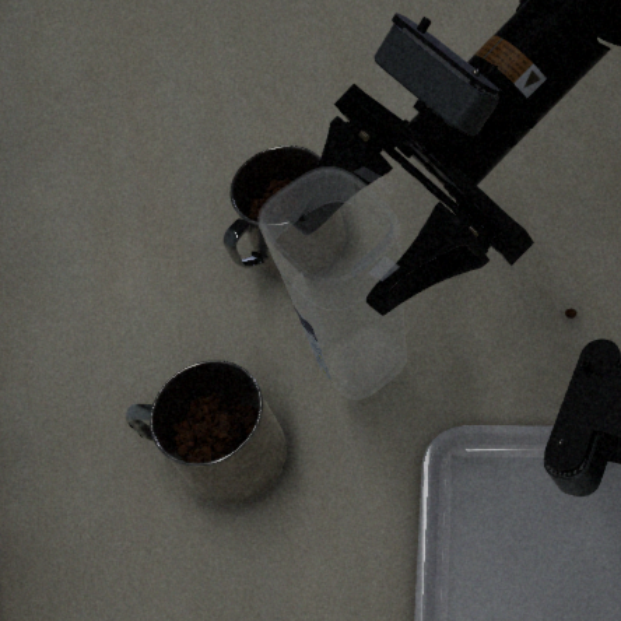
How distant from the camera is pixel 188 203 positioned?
895 millimetres

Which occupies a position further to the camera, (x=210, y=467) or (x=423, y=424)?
(x=423, y=424)

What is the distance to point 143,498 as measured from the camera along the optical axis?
75.0cm

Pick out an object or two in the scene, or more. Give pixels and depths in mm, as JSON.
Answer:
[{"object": "steel mug", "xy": [227, 479], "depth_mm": 691}, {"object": "clear container", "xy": [327, 258], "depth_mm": 564}]

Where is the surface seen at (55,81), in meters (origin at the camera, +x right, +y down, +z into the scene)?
(-0.261, -0.235, 1.017)

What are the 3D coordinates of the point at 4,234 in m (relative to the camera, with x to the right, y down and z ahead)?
(-0.281, -0.071, 0.921)

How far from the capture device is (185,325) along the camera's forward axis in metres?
0.825

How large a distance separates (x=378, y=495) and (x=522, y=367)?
147 millimetres

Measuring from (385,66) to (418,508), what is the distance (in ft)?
1.053

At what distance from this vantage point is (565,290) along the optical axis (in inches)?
30.20

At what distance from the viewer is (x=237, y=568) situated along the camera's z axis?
2.316ft

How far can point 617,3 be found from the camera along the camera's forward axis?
0.555m

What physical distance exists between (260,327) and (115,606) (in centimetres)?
24.0

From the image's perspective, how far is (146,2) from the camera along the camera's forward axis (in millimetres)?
1055

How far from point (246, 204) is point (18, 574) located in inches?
13.24

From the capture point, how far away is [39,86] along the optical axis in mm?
1019
